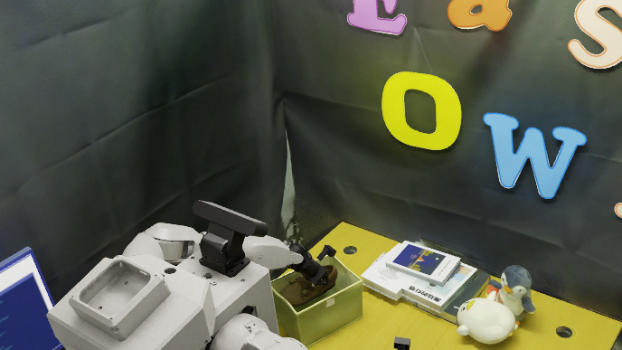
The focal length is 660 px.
will need to grip the white plush duck @ (480, 326), how wide is it
(Unit: metres) Tell me briefly.
That'd be about 0.19 m.

Depth to the white book @ (392, 287), please. (Unit: metres) Tell me briefly.
About 2.37 m from the camera.

